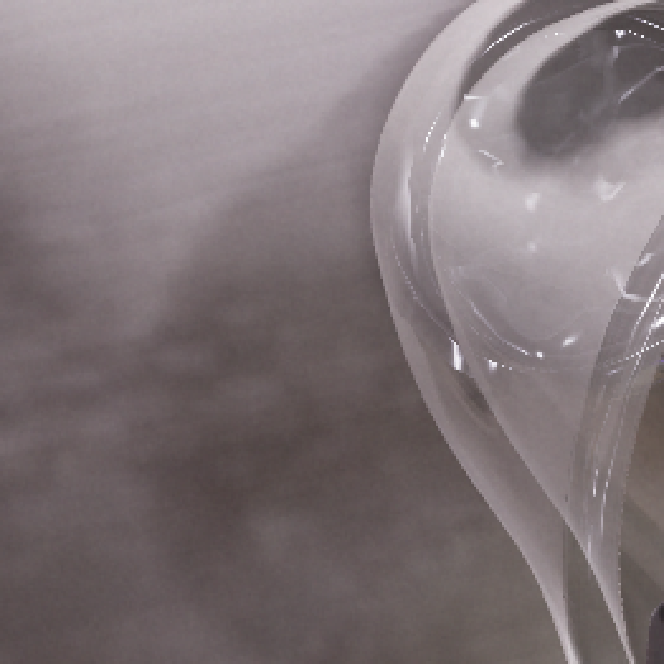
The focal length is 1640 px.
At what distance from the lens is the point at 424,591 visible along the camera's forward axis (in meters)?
0.245

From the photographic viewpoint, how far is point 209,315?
0.226m

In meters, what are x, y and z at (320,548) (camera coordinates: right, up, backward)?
(-0.002, -0.032, -0.240)

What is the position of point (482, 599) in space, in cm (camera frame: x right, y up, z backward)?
(2.3, -4.1, -24.8)

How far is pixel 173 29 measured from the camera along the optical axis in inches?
8.42

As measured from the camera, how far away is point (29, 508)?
0.228 meters

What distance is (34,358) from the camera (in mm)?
222

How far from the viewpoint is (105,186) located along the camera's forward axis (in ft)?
0.714

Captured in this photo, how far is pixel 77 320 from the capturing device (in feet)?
0.728

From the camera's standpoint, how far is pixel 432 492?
9.49 inches

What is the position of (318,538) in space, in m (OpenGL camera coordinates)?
(-0.002, -0.030, -0.239)

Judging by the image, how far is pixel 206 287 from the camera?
22.5 cm

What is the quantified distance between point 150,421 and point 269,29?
5.6 centimetres
